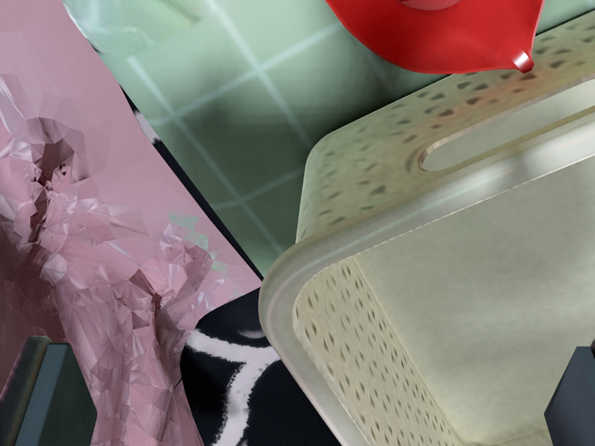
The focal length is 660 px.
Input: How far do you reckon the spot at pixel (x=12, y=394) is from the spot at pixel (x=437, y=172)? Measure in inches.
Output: approx. 5.9 inches
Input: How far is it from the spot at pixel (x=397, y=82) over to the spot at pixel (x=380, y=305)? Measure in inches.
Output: approx. 4.7 inches
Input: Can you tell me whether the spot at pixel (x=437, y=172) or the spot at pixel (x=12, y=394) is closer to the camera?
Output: the spot at pixel (x=12, y=394)
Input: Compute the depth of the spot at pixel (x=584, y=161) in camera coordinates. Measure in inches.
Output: approx. 11.7 inches
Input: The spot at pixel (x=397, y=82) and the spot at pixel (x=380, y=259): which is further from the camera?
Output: the spot at pixel (x=380, y=259)
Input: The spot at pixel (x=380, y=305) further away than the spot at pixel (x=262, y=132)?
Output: yep
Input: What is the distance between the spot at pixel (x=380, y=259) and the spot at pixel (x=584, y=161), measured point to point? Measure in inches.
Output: approx. 4.1 inches
